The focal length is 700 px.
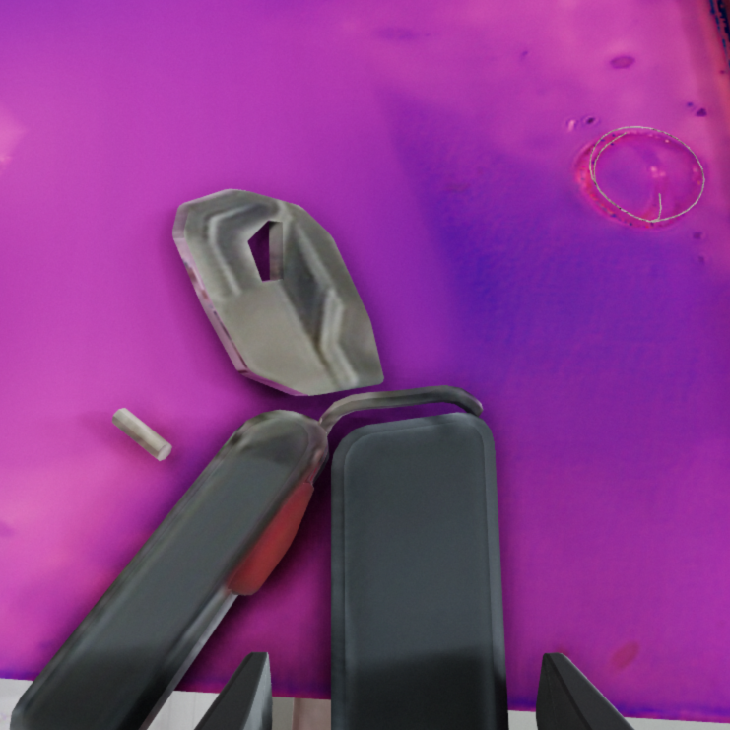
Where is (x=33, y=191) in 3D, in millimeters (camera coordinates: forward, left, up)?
(167, 78, 41)

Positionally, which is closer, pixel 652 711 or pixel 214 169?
pixel 652 711

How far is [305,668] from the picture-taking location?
129 mm

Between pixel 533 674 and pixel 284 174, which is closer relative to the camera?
pixel 533 674

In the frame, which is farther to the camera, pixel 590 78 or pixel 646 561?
pixel 590 78

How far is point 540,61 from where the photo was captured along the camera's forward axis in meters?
0.180

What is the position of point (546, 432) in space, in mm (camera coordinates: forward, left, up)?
(143, -37, -14)

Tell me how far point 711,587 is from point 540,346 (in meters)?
0.057

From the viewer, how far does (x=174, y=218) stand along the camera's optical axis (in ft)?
0.536

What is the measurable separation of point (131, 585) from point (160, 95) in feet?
0.396

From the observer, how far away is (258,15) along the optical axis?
187 mm

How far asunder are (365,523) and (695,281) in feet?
0.304

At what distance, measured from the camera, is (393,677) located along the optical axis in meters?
0.113

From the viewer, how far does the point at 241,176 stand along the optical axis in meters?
0.167

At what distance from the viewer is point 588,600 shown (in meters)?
0.132

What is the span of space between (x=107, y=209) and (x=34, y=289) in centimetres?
2.5

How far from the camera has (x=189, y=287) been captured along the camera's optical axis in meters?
0.156

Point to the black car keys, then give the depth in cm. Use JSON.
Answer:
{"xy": [430, 646], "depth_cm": 11.5}
